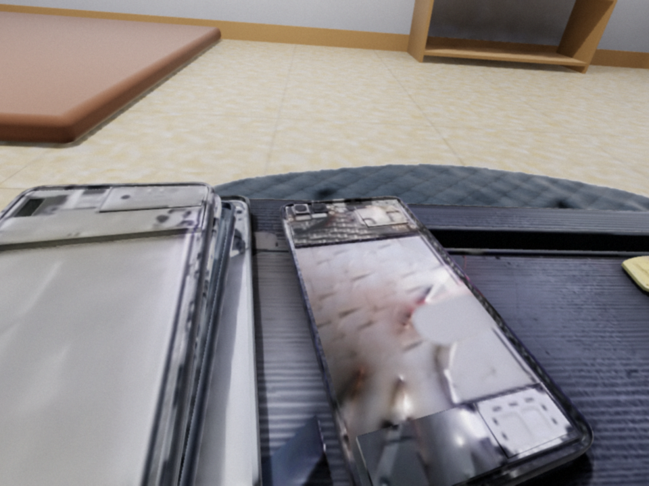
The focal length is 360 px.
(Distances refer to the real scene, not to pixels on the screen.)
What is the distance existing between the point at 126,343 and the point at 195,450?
0.03 meters

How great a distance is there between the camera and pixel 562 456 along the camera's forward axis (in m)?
0.10

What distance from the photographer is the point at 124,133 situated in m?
0.98

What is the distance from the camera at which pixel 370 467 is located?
0.314 ft

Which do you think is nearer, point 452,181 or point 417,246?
point 417,246

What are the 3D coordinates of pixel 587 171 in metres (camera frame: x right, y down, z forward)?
(0.707, -0.193, 0.939)

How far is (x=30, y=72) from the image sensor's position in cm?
114.8

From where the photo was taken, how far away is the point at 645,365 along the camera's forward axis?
0.437 ft

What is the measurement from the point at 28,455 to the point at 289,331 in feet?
0.27

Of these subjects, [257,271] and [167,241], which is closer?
[167,241]

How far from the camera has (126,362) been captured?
8.3 cm

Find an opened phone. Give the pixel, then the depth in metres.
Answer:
[407,339], 0.133 metres

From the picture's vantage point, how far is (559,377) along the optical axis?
128 mm

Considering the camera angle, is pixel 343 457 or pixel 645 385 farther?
pixel 645 385

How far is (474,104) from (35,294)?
5.213ft

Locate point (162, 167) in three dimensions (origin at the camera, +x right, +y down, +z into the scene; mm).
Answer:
(-361, -171, 833)

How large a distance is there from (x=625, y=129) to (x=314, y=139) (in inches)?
45.15

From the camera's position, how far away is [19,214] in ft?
0.41
